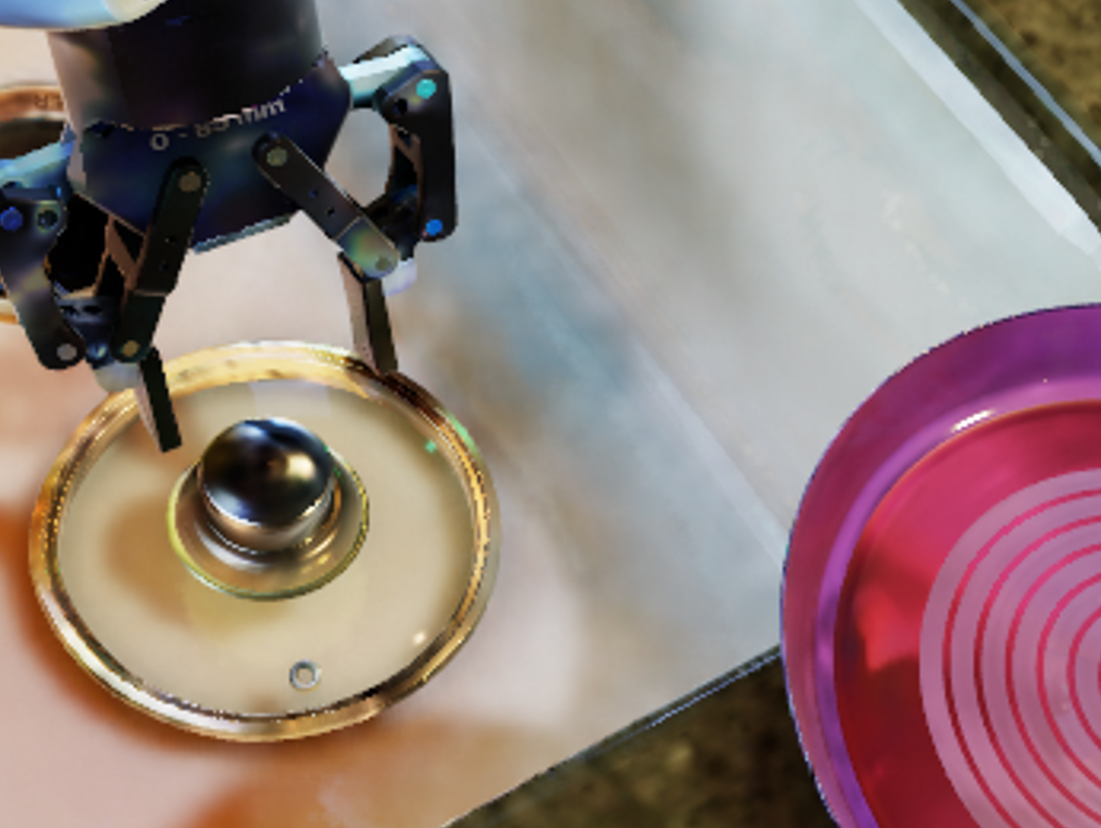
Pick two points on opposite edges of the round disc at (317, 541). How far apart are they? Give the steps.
Actual size ≈ 15.7 cm
Opposite edges: (28, 541), (502, 541)
Apparent size = 502 − 28 = 474 px
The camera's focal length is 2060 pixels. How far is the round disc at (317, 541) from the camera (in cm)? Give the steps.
Distance from the camera = focal length × actual size / apparent size = 2060 × 15.7 / 474 = 68.2 cm
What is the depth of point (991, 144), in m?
0.587
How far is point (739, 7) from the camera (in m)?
0.648
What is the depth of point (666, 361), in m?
0.753
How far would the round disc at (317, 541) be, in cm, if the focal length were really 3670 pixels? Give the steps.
Distance from the camera = focal length × actual size / apparent size = 3670 × 15.7 / 474 = 121.6 cm
